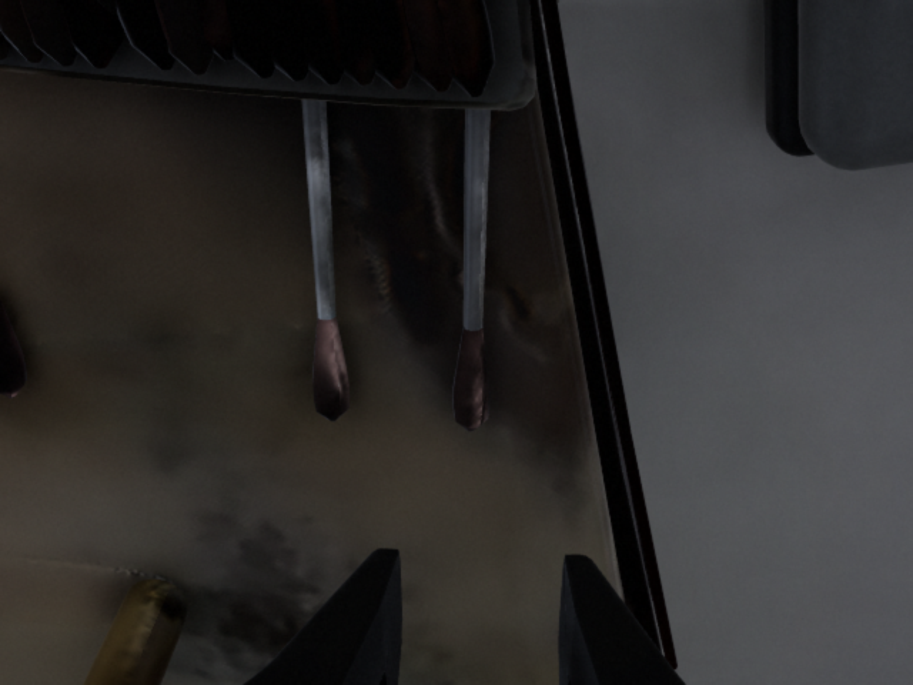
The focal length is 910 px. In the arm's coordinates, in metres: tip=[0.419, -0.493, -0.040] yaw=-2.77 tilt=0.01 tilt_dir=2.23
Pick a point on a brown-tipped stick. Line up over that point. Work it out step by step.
Brown-tipped stick: pixel (472, 404)
Spot straight below the gripper: (488, 399)
Offset right in the picture ~ -0.003 m
Offset up in the picture ~ 0.000 m
Picture right, in the arm's axes = (cos(yaw), sin(yaw)) = (cos(-2.77), sin(-2.77)) = (-0.932, -0.363)
Picture up, in the arm's axes = (-sin(yaw), cos(yaw)) = (0.363, -0.932)
Move = offset right * picture right + offset up * picture up = -0.003 * (-0.932, -0.363) + 0.000 * (0.363, -0.932) = (0.003, 0.001) m
Goal = tip + move = (0.419, -0.493) + (0.003, 0.001) = (0.422, -0.492) m
Length of the move = sqrt(0.003**2 + 0.001**2) = 0.003 m
Lined up to begin with (within 0.02 m)? 0.003 < 0.02, so yes
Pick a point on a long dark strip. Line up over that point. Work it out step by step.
Long dark strip: pixel (574, 160)
Spot straight below the gripper: (488, 399)
Offset right in the picture ~ 0.015 m
Offset up in the picture ~ 0.031 m
Picture right, in the arm's axes = (cos(yaw), sin(yaw)) = (cos(-2.77), sin(-2.77)) = (-0.932, -0.363)
Picture up, in the arm's axes = (-sin(yaw), cos(yaw)) = (0.363, -0.932)
Move = offset right * picture right + offset up * picture up = 0.015 * (-0.932, -0.363) + 0.031 * (0.363, -0.932) = (-0.003, -0.034) m
Goal = tip + move = (0.419, -0.493) + (-0.003, -0.034) = (0.416, -0.527) m
Length of the move = sqrt((-0.003)**2 + (-0.034)**2) = 0.034 m
Lined up to begin with (within 0.02 m)? 0.034 >= 0.02, so no
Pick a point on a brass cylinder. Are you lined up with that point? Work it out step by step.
Brass cylinder: pixel (141, 640)
Spot straight below the gripper: (488, 399)
Offset right in the picture ~ -0.062 m
Offset up in the picture ~ -0.044 m
Picture right, in the arm's axes = (cos(yaw), sin(yaw)) = (cos(-2.77), sin(-2.77)) = (-0.932, -0.363)
Picture up, in the arm's axes = (-sin(yaw), cos(yaw)) = (0.363, -0.932)
Move = offset right * picture right + offset up * picture up = -0.062 * (-0.932, -0.363) + (-0.044) * (0.363, -0.932) = (0.042, 0.064) m
Goal = tip + move = (0.419, -0.493) + (0.042, 0.064) = (0.461, -0.429) m
Length of the move = sqrt(0.042**2 + 0.064**2) = 0.077 m
Lined up (within 0.02 m)? 0.077 >= 0.02, so no
